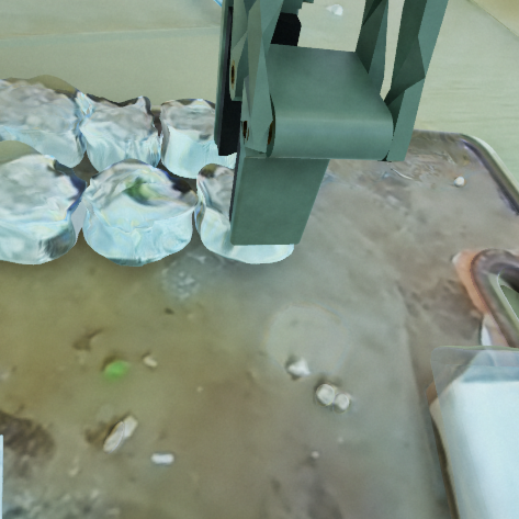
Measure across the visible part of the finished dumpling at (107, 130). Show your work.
True span ≈ 3.0 cm
Edge pixels: (82, 133), (155, 127)
Span in pixels = sqrt((155 - 82)^2 + (133 - 127)^2) = 73 px
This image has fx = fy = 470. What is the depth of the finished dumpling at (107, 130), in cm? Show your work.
Depth = focal length * true span / span in pixels = 470 * 3.0 / 73 = 19.3 cm
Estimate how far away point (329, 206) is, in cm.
20.8
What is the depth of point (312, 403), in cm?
14.5
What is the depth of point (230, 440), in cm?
13.2
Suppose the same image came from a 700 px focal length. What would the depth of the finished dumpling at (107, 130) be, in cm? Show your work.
Depth = focal length * true span / span in pixels = 700 * 3.0 / 73 = 28.8 cm
